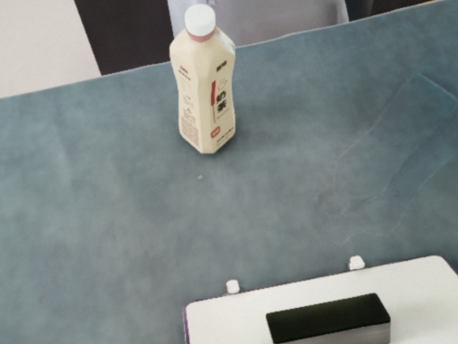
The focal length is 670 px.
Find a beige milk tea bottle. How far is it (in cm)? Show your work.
Pixel: (213, 122)
Edge pixels: (178, 92), (231, 86)
Span in pixels = sqrt((231 - 178)^2 + (92 - 86)^2) = 53 px
Physical span: about 6.1 cm
Distance from the camera = focal length * physical span / span in pixels = 670 * 6.1 / 53 = 77.1 cm
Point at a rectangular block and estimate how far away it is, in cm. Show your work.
Pixel: (308, 327)
Edge pixels: (270, 339), (390, 316)
Span in pixels = sqrt((390 - 270)^2 + (339 - 316)^2) = 122 px
Physical span: about 11.2 cm
Distance from the camera = focal length * physical span / span in pixels = 670 * 11.2 / 122 = 61.5 cm
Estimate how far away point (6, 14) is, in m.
1.866
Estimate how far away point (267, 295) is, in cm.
73.0
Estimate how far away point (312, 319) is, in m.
0.626
